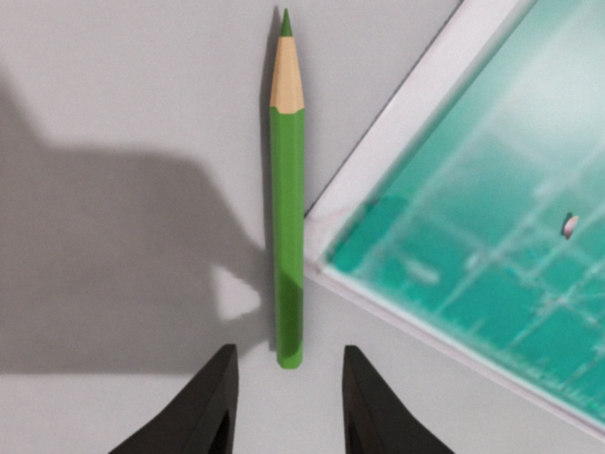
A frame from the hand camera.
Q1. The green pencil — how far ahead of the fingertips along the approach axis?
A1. approx. 1.4 cm

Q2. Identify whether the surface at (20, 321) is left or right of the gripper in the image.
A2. left

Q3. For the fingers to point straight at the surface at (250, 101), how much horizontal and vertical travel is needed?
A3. 0.9 cm to the left, 6.0 cm up

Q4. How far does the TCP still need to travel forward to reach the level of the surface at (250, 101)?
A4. approx. 2.2 cm

